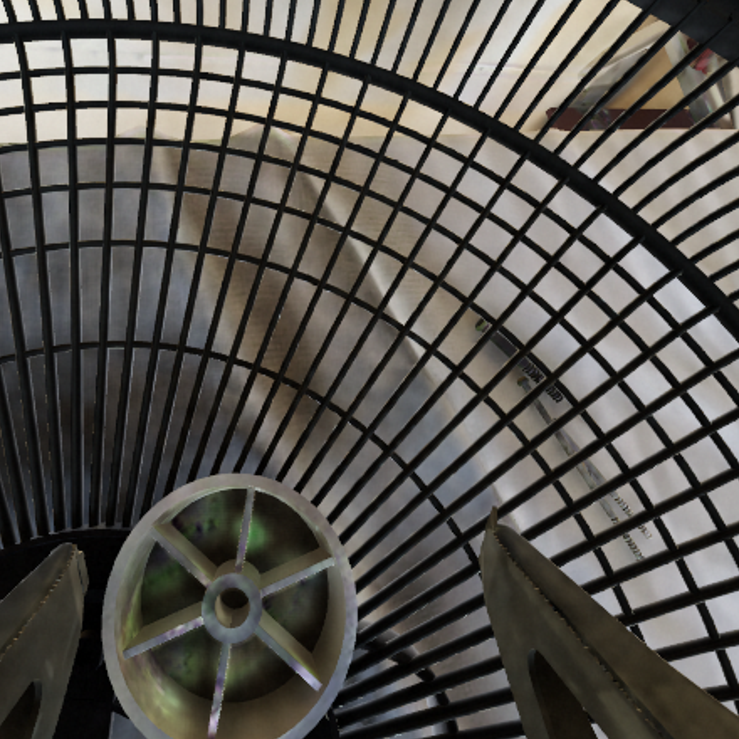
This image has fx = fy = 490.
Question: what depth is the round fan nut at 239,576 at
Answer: ~11.1 centimeters.

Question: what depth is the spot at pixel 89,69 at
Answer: ~12.0 centimeters.

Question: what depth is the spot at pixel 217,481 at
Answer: ~11.2 centimeters.

